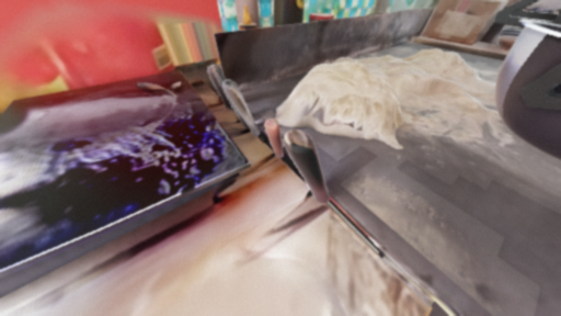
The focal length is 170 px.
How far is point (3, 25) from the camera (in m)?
0.292
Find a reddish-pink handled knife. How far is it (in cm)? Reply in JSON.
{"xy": [270, 123], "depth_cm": 21.4}
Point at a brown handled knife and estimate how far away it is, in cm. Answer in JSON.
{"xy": [312, 173], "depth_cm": 17.6}
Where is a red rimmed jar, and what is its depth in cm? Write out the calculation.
Position in the image: (321, 18)
Opposite edges: (308, 17), (334, 17)
Size in pixels = 334 - 308 = 26 px
Real size ≈ 7.2 cm
Depth = focal length · real size / size in pixels = 170 · 7.2 / 26 = 47.1 cm
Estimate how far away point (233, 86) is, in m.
0.250
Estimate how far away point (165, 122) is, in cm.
26.4
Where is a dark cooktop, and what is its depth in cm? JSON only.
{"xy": [117, 184], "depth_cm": 18.3}
